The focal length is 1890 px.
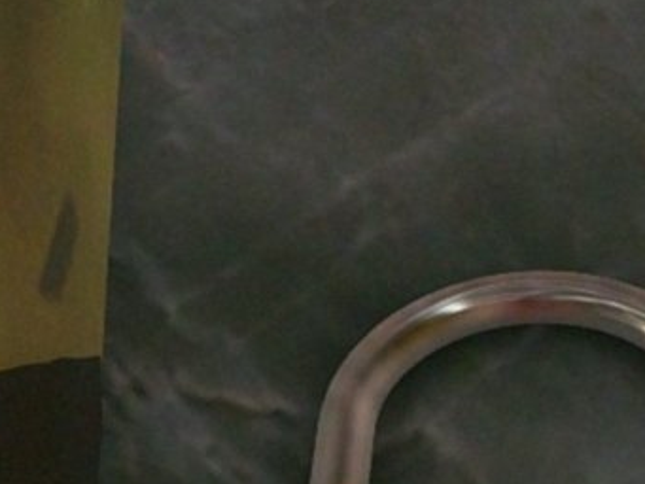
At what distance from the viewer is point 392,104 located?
0.161 m

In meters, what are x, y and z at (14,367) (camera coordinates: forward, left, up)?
(0.109, 0.017, -0.007)

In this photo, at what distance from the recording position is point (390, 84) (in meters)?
0.163

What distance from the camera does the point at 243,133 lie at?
0.527 ft

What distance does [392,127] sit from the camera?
159mm

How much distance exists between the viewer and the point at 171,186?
0.517ft

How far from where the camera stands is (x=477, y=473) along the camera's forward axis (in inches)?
5.35

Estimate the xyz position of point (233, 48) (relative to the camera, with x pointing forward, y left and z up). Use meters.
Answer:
(0.168, 0.008, 0.017)

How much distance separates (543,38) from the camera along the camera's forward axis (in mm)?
164

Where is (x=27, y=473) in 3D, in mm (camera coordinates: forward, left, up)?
(110, 17, -13)

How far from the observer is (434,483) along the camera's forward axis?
0.445ft

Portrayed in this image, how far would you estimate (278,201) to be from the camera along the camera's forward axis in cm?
15.5
